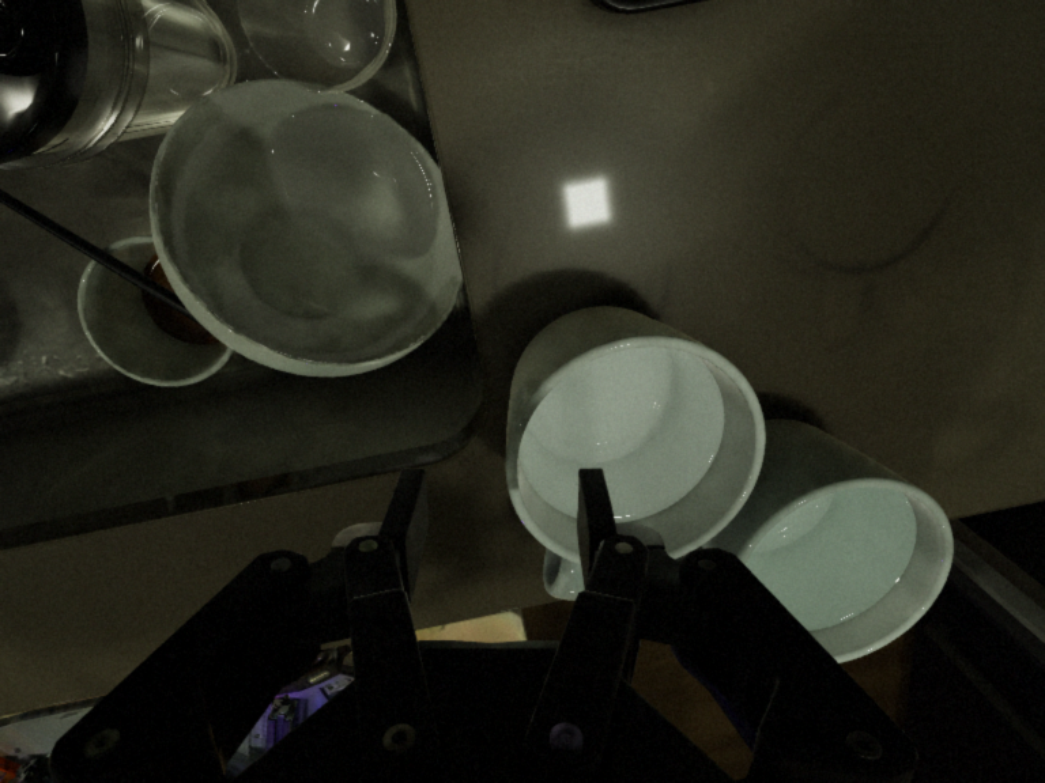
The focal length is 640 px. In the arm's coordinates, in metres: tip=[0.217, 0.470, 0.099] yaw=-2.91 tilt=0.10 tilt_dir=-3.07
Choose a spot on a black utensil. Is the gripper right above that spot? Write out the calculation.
Black utensil: at (55, 229)
Going straight down, the gripper lands at: (488, 385)
Error right in the picture ≈ -0.224 m
Error up in the picture ≈ 0.054 m
Picture right, in the arm's axes = (cos(yaw), sin(yaw)) = (cos(-2.91), sin(-2.91)) = (-0.973, -0.230)
Picture up, in the arm's axes = (-sin(yaw), cos(yaw)) = (0.230, -0.973)
Move = error right × picture right + error up × picture up = -0.224 × (-0.973, -0.230) + 0.054 × (0.230, -0.973) = (0.230, -0.001) m
New position = tip + move = (0.217, 0.470) + (0.230, -0.001) = (0.447, 0.469) m
Distance to move = √(0.230² + (-0.001)²) = 0.230 m
Lined up (within 0.02 m)? 0.230 ≥ 0.02, so no
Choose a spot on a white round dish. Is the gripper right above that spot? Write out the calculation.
White round dish: at (321, 189)
Going straight down, the gripper lands at: (488, 385)
Error right in the picture ≈ -0.091 m
Error up in the picture ≈ 0.068 m
Picture right, in the arm's axes = (cos(yaw), sin(yaw)) = (cos(-2.91), sin(-2.91)) = (-0.973, -0.230)
Picture up, in the arm's axes = (-sin(yaw), cos(yaw)) = (0.230, -0.973)
Move = error right × picture right + error up × picture up = -0.091 × (-0.973, -0.230) + 0.068 × (0.230, -0.973) = (0.104, -0.045) m
New position = tip + move = (0.217, 0.470) + (0.104, -0.045) = (0.321, 0.425) m
Distance to move = √(0.104² + (-0.045)²) = 0.113 m
Lined up (within 0.02 m)? 0.113 ≥ 0.02, so no
